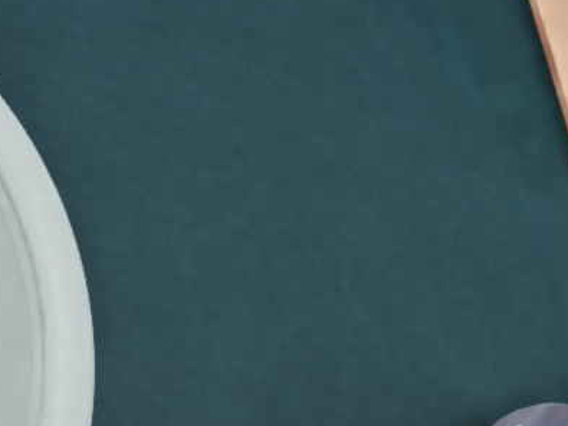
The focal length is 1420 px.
Estimate the distance between the camera and point <239, 128>. Roughly is fine. Don't use digits.
Fifty-four centimetres
What distance separates point <174, 241> from the camera? Roughly is fine. Don't use digits.
Fifty-one centimetres
Along the viewing direction, how far away is point <481, 82>? Roughly is fine. Don't use digits.
Fifty-nine centimetres
For this image, determine the depth of point <368, 10>. Roughly is fine. Don't use digits.
Fifty-nine centimetres
